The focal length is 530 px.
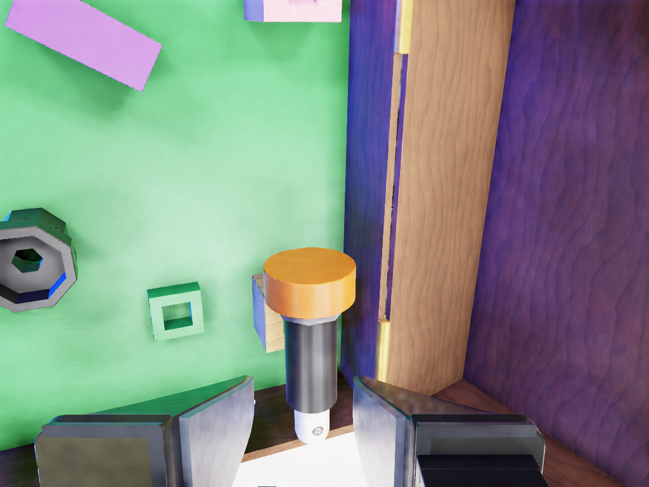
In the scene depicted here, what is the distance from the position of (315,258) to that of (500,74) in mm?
98

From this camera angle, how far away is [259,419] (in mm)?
231

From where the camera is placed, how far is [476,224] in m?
0.223

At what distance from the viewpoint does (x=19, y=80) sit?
0.167 meters

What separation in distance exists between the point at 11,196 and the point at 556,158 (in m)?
0.191

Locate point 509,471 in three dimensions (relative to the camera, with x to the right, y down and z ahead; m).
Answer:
(0.036, 0.044, 0.103)

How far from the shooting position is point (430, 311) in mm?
224

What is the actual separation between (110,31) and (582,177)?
0.523 feet

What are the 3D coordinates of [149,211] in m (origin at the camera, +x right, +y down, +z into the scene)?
(-0.065, -0.012, 0.198)

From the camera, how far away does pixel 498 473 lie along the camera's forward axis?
0.103m

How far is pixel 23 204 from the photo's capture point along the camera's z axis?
0.595ft

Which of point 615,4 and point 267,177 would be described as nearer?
point 615,4

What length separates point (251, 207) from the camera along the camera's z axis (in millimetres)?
212

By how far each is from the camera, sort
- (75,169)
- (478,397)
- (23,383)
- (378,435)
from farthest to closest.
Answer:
1. (478,397)
2. (23,383)
3. (75,169)
4. (378,435)

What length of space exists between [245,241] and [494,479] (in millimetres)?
140

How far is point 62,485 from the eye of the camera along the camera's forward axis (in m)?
0.111

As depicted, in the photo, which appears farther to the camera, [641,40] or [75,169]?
[75,169]
